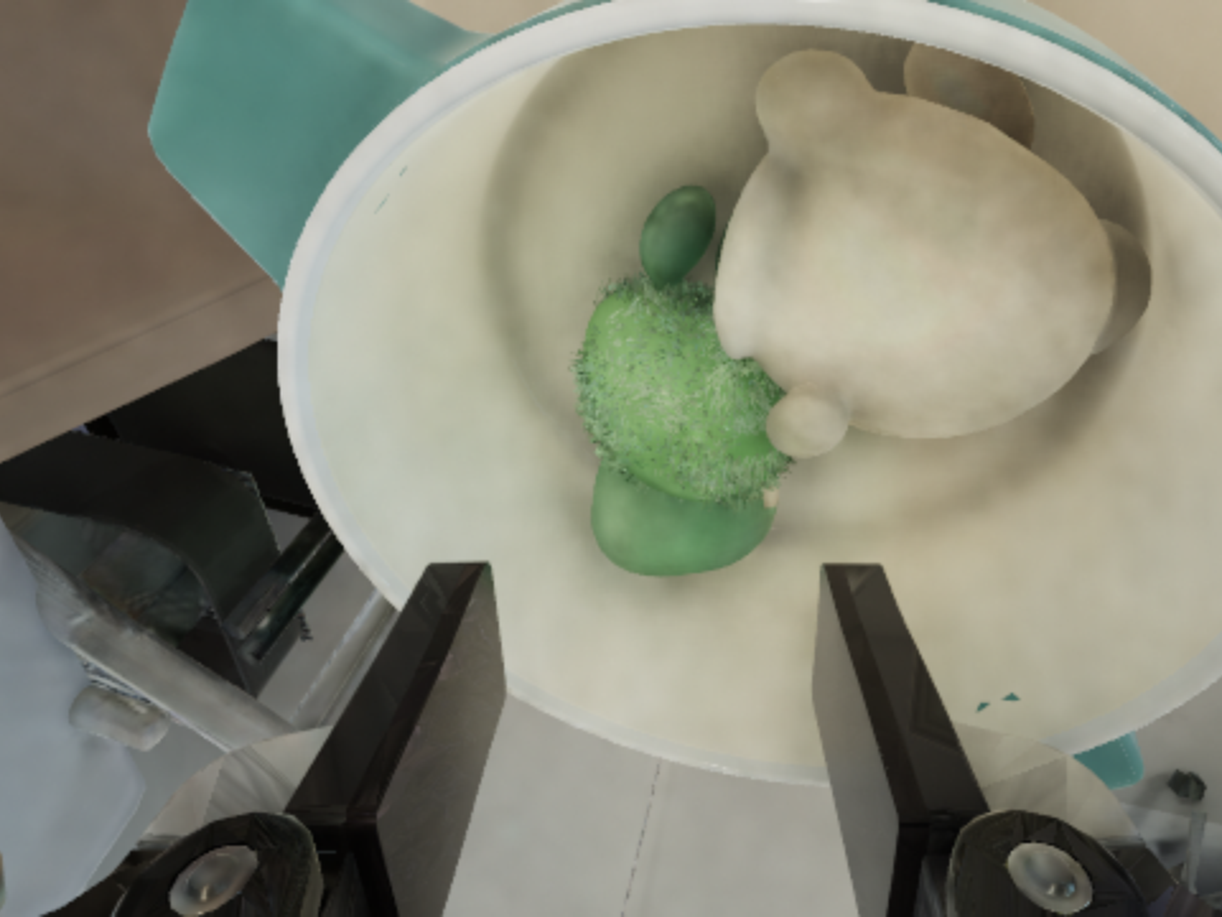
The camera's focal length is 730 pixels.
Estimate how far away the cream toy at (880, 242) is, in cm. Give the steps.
Real size ~ 4.7 cm
Edges: (718, 266), (1094, 212)
Size in pixels = sqrt((1094 - 718)**2 + (266 - 212)**2) = 380 px
Depth = focal length * real size / size in pixels = 730 * 4.7 / 380 = 9.0 cm
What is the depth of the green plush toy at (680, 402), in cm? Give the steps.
Real size ~ 6.8 cm
Edges: (652, 209), (705, 573)
Size in pixels = sqrt((705 - 652)**2 + (573 - 209)**2) = 368 px
Depth = focal length * real size / size in pixels = 730 * 6.8 / 368 = 13.5 cm
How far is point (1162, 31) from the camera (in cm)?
10.0
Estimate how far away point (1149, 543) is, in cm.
10.9
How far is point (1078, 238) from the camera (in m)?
0.087
